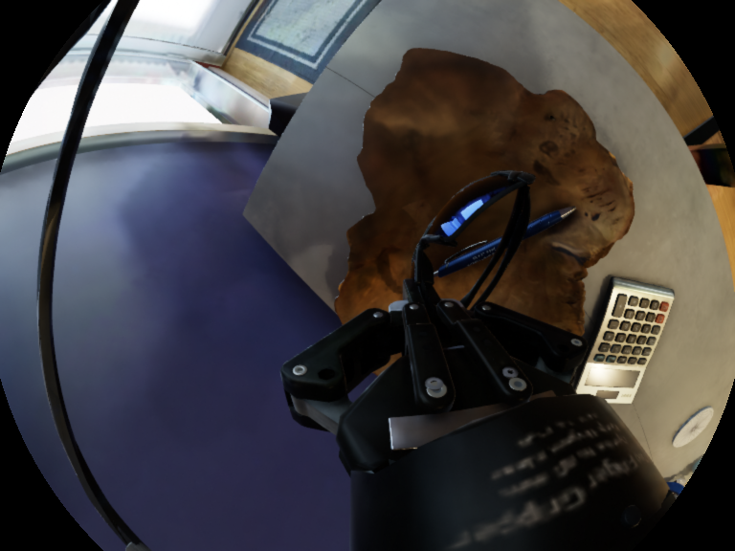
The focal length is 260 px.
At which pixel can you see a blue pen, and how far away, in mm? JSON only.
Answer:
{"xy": [471, 259], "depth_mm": 213}

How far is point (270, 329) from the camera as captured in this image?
28.2 centimetres

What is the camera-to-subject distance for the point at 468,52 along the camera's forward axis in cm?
16.6

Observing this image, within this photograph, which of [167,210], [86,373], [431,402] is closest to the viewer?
[431,402]

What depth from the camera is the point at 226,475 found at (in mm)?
148

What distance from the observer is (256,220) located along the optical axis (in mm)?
324

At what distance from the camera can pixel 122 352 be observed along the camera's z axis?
0.154 m

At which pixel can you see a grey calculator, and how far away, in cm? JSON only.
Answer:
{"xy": [617, 371], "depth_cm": 18.5}

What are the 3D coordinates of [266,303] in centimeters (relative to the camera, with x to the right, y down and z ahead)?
(-12.3, 3.4, 30.3)

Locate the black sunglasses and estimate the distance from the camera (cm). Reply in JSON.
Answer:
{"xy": [437, 230], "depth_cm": 14.4}

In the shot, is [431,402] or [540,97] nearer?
[431,402]

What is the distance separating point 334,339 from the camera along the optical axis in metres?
0.102

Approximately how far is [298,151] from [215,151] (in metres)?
0.344

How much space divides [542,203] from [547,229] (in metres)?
0.022

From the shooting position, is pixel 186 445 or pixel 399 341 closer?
pixel 399 341

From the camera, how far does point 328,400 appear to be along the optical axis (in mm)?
79

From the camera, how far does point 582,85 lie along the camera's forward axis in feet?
0.442

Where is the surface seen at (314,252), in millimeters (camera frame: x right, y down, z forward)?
(-62, -28, 304)

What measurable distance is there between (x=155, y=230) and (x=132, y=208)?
58mm

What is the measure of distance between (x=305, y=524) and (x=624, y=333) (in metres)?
0.358
